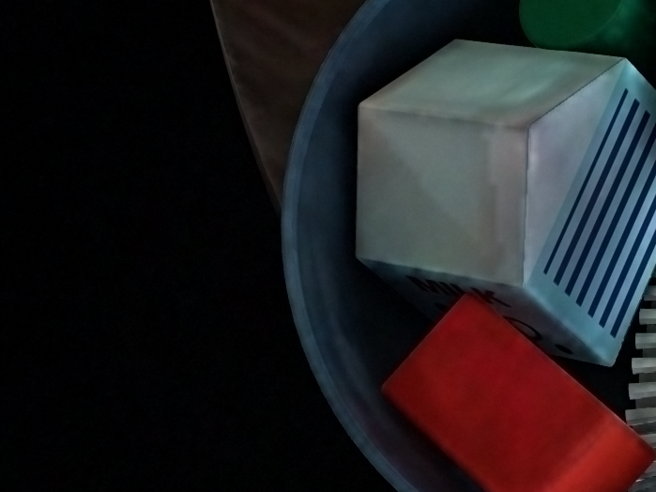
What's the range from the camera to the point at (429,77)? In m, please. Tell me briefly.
Depth: 0.756 metres.
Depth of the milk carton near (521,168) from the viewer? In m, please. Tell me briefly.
Around 0.720 metres.
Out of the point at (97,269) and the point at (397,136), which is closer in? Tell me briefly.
Going with the point at (397,136).
